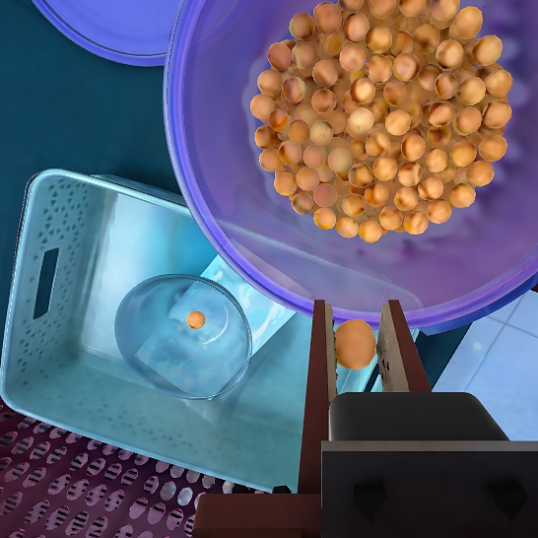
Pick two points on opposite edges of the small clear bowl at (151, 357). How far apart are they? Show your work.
Real size ≈ 12.2 cm
Opposite edges: (115, 336), (252, 336)
Apparent size = 252 - 115 = 137 px
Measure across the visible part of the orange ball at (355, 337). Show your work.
Real size ≈ 1.7 cm
Opposite edges: (355, 319), (355, 369)
Apparent size = 369 - 319 = 50 px
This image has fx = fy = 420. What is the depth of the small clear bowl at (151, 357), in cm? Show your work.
Depth = focal length * real size / apparent size = 420 * 12.2 / 137 = 37.4 cm
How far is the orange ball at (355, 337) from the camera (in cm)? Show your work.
Depth = focal length * real size / apparent size = 420 * 1.7 / 50 = 14.3 cm
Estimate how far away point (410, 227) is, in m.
0.300
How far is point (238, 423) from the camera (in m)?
0.439
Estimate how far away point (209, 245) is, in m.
0.400
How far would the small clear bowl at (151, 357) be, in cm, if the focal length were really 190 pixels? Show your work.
Depth = focal length * real size / apparent size = 190 * 12.2 / 137 = 16.9 cm
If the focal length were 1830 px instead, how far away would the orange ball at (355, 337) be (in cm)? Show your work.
Depth = focal length * real size / apparent size = 1830 * 1.7 / 50 = 62.2 cm
